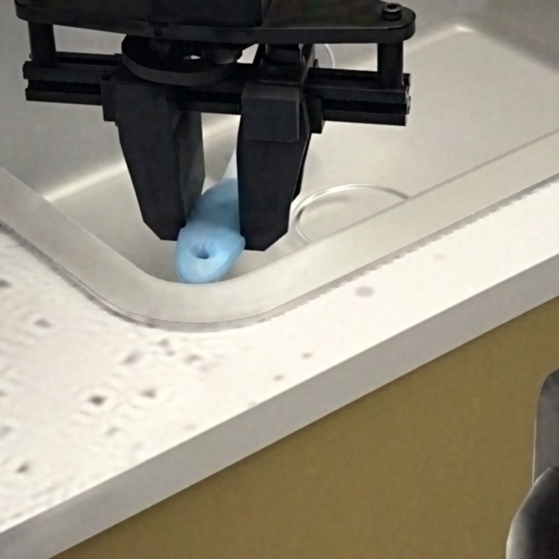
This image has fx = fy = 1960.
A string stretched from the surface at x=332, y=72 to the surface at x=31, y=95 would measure 8 centimetres.
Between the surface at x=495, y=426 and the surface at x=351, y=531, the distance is 4 centimetres.
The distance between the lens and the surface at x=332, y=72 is 49 centimetres.
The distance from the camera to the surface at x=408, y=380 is 42 centimetres.
